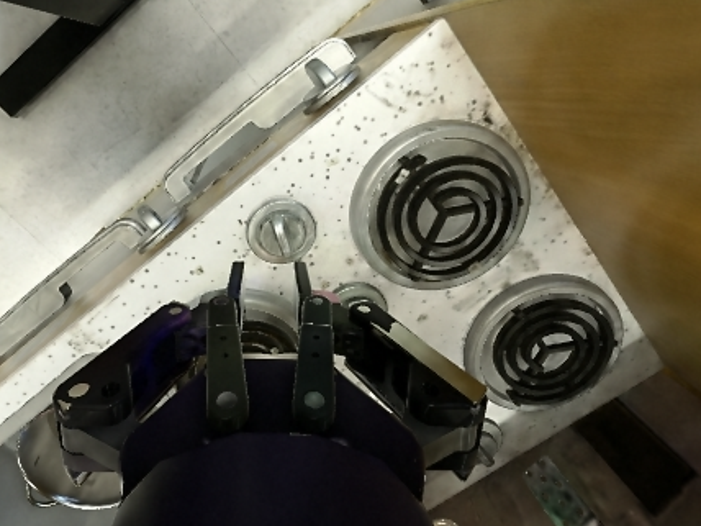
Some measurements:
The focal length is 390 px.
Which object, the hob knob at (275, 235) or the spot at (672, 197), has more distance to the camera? hob knob at (275, 235)
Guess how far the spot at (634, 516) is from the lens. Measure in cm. 40.6
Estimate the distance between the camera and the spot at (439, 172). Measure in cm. 29.6
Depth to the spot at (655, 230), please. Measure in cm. 26.6
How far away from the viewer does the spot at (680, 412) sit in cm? 43.1
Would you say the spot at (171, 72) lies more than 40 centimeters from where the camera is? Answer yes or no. Yes.
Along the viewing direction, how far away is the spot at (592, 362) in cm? 40.6
